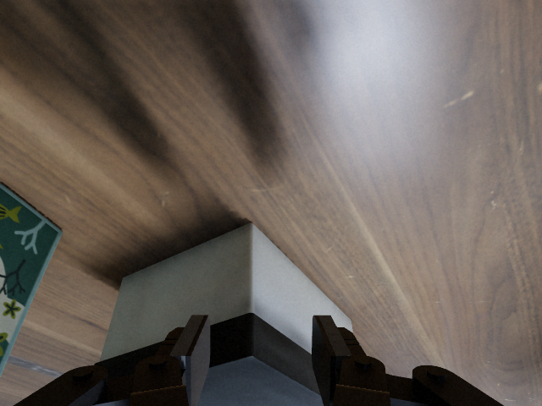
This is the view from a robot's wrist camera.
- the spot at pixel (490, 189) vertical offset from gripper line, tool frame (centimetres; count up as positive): +5.8
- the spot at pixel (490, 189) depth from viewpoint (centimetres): 21.3
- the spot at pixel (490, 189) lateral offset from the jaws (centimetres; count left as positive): -13.1
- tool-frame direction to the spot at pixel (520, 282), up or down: down
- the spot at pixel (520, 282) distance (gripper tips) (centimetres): 24.4
